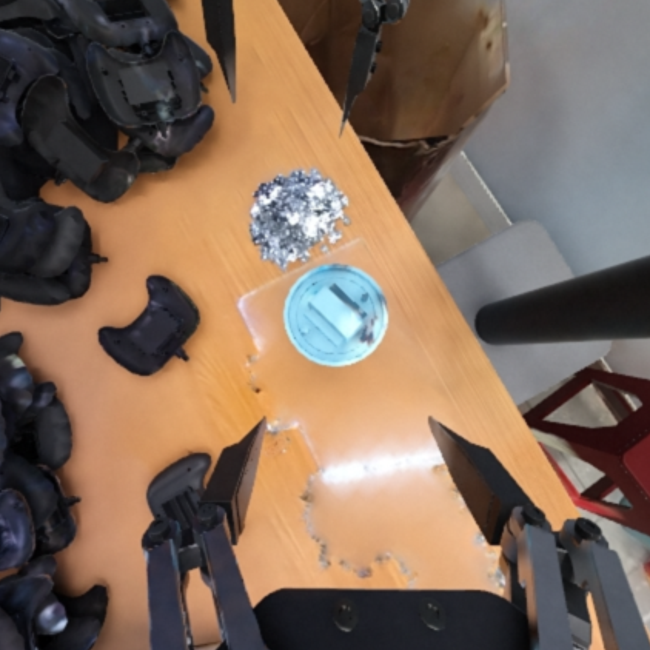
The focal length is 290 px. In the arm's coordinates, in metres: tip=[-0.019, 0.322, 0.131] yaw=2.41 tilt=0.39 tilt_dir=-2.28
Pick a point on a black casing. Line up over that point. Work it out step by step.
Black casing: pixel (14, 546)
Where the gripper would land: (330, 379)
Gap right in the picture ≈ -0.358 m
Gap up in the picture ≈ -0.183 m
Picture right, in the arm's axes = (cos(yaw), sin(yaw)) = (cos(2.41), sin(2.41)) = (-0.744, 0.668)
Picture up, in the arm's axes = (-sin(yaw), cos(yaw)) = (-0.668, -0.744)
Move = gap right × picture right + gap up × picture up = -0.358 × (-0.744, 0.668) + (-0.183) × (-0.668, -0.744) = (0.389, -0.103) m
New position = tip + move = (-0.019, 0.322) + (0.389, -0.103) = (0.370, 0.219) m
Length of the move = √(0.389² + (-0.103)²) = 0.402 m
Lined up before the move (within 0.02 m)? 0.402 ≥ 0.02, so no
